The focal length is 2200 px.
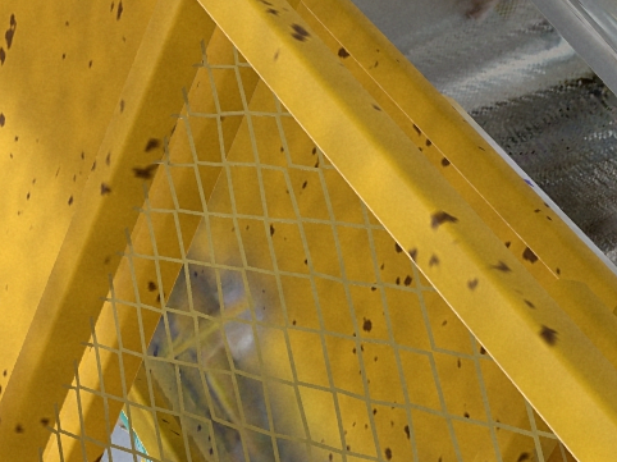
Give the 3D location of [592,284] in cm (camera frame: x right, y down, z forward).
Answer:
(8.3, 1.6, 64.6)

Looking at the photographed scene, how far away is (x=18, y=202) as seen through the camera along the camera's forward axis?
2.116 ft

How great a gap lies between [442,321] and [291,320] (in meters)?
0.08

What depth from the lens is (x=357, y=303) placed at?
0.75m

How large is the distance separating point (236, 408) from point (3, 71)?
0.602 ft

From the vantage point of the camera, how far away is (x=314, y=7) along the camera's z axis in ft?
2.61

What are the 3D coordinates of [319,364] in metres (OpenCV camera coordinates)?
(0.004, 0.046, 0.760)

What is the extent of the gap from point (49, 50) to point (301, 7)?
0.19m

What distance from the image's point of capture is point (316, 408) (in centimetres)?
75.6

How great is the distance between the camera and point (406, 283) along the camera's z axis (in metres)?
0.73

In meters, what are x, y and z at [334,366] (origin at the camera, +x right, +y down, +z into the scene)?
(0.009, 0.046, 0.753)

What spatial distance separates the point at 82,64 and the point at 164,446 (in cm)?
22.2

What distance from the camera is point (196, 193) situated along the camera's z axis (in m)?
0.55

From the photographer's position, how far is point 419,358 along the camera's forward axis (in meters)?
0.72

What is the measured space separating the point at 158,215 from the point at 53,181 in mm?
81

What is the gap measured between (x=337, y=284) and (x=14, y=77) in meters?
0.16

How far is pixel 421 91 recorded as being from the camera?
28.87 inches

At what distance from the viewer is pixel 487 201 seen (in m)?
0.69
